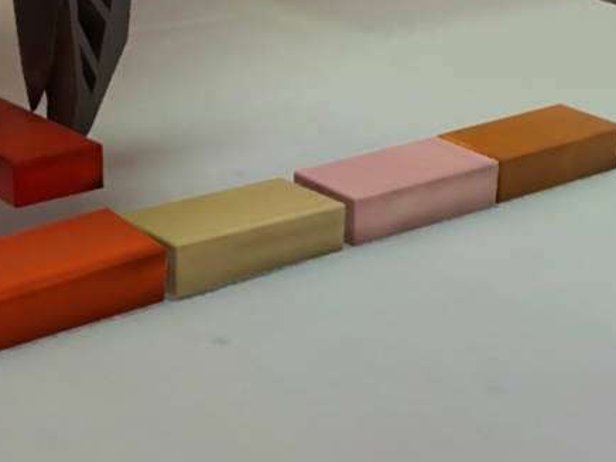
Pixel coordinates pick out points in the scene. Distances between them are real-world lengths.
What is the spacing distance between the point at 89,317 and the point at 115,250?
0.060ft

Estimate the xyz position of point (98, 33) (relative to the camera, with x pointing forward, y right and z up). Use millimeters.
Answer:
(483, -57, 54)

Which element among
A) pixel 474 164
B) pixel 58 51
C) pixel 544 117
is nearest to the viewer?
pixel 58 51

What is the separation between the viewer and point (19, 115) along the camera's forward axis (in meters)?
0.487

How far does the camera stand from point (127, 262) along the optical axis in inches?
17.18

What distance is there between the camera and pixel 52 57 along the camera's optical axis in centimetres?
48.0

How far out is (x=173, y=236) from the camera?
1.478 feet

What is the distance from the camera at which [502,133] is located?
21.25 inches

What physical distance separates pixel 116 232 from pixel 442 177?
0.103m

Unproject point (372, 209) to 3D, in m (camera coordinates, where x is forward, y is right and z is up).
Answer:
(0.488, 0.018, 0.006)

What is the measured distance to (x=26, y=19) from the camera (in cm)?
48.5

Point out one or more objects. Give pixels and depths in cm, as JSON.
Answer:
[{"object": "orange block", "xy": [544, 147], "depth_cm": 53.0}, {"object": "pink block", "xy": [440, 190], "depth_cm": 50.3}, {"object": "yellow-tan block", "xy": [273, 209], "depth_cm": 47.4}, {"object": "red block", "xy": [26, 153], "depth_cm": 45.8}]

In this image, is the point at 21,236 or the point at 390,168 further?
the point at 390,168

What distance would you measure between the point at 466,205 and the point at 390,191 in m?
0.032

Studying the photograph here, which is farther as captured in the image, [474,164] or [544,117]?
[544,117]

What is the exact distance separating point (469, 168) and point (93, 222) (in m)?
0.117

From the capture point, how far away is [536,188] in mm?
532

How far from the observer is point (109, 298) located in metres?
0.437
